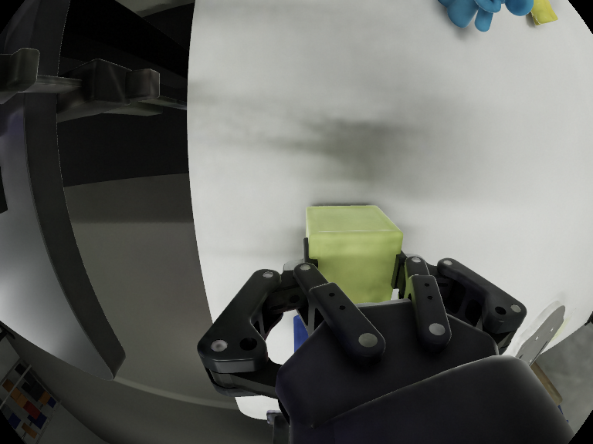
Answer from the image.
Is point <540, 105> located more distant from the camera compared to the gray metal plate at <536, 344>?

no

Is point <222, 354> located more distant from the camera compared to point <414, 30>?

no

Is point <93, 332> located more distant from the camera compared to point <393, 173>?

no

Is point <426, 231> located more distant from the camera compared to point <357, 61>?

yes

